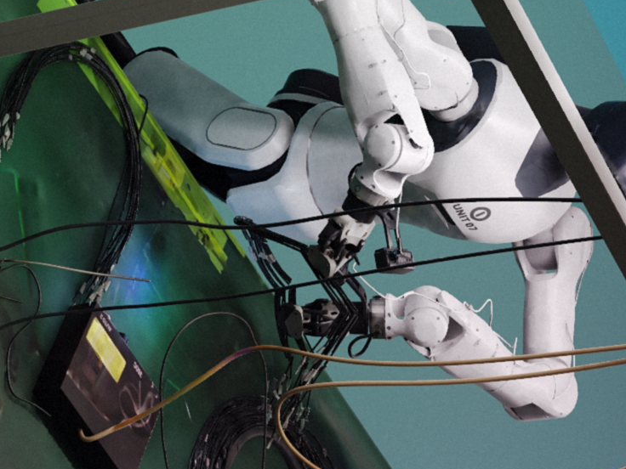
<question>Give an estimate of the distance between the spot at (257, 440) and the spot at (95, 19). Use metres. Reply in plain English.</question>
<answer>From the spot at (257, 440) to the spot at (95, 19) it is 1.61 m.</answer>
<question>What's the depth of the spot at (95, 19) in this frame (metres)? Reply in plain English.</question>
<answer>From the lens, the spot at (95, 19) is about 3.16 m away.</answer>
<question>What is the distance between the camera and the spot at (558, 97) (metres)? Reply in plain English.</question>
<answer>The camera sees the spot at (558, 97) at a depth of 3.35 m.</answer>
